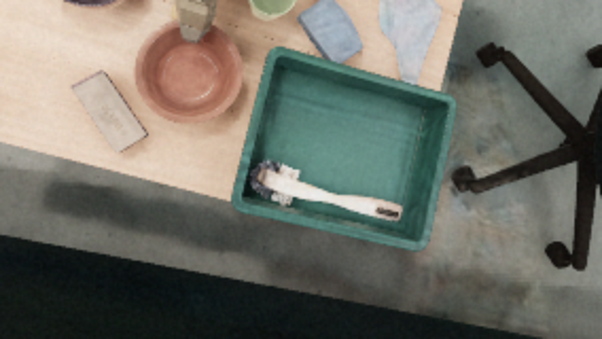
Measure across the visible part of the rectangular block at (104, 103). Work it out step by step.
Actual size ≈ 12.7 cm
Edge pixels: (87, 77), (133, 145)
Size in the image = sqrt((133 - 87)^2 + (145 - 77)^2) = 82 px
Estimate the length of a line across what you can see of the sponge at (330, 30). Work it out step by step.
Actual size ≈ 11.3 cm
Edge pixels: (313, 4), (349, 58)
Size in the image = sqrt((349 - 313)^2 + (58 - 4)^2) = 65 px
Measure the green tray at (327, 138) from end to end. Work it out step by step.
Actual size ≈ 33.5 cm
Edge pixels: (248, 126), (442, 175)
Size in the image = sqrt((442 - 248)^2 + (175 - 126)^2) = 200 px
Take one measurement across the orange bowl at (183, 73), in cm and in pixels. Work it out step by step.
Actual size ≈ 16.7 cm
Edge pixels: (133, 72), (243, 72)
Size in the image = 243 - 133 = 110 px
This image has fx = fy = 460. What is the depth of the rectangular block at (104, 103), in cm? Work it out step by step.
Depth = focal length * actual size / size in the image = 460 * 12.7 / 82 = 71.2 cm
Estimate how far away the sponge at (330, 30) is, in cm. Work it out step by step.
Depth = focal length * actual size / size in the image = 460 * 11.3 / 65 = 80.0 cm
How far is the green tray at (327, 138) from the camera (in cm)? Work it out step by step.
Depth = focal length * actual size / size in the image = 460 * 33.5 / 200 = 77.0 cm
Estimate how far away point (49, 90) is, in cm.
73.5
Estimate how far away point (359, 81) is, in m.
0.784
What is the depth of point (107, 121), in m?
0.716
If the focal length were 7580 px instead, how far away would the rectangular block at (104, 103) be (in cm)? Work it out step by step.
Depth = focal length * actual size / size in the image = 7580 * 12.7 / 82 = 1174.0 cm
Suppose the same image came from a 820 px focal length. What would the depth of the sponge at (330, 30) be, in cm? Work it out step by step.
Depth = focal length * actual size / size in the image = 820 * 11.3 / 65 = 142.6 cm
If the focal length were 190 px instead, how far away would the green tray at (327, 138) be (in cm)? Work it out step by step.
Depth = focal length * actual size / size in the image = 190 * 33.5 / 200 = 31.8 cm
